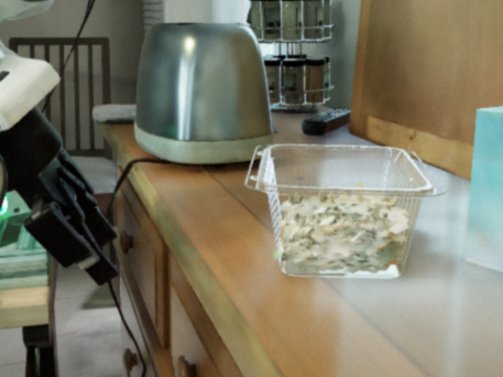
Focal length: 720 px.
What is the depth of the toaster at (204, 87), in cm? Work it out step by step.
Physical span ≈ 18.4 cm
Edge pixels: (204, 23), (204, 166)
Span in pixels = 166 − 23 = 143 px
Depth = focal length × physical span ÷ span in pixels = 720 × 18.4 ÷ 143 = 92.6 cm
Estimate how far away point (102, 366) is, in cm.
224.3
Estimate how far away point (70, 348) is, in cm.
235.4
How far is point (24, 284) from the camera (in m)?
0.887
